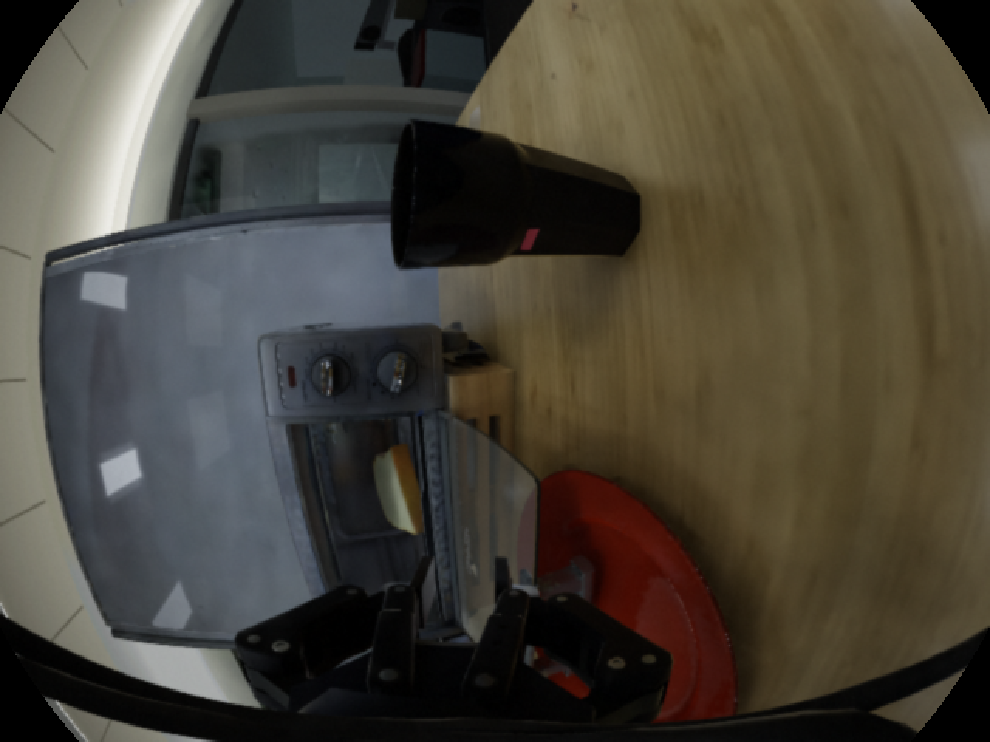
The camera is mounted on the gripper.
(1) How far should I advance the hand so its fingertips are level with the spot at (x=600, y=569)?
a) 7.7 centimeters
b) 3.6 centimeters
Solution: a)
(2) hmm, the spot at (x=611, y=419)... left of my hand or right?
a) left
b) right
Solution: b)
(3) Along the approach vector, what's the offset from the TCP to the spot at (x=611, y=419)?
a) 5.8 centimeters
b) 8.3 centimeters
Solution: a)
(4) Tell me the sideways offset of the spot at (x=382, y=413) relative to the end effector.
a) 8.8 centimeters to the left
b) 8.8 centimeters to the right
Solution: a)
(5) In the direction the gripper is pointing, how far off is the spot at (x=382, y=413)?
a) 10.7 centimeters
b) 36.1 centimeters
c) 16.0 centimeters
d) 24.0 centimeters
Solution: c)
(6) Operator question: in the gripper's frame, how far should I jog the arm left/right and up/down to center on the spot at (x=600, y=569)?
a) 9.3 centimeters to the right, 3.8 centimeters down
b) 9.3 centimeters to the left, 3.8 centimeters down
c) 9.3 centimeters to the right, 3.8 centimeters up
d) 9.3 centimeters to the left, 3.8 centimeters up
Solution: a)
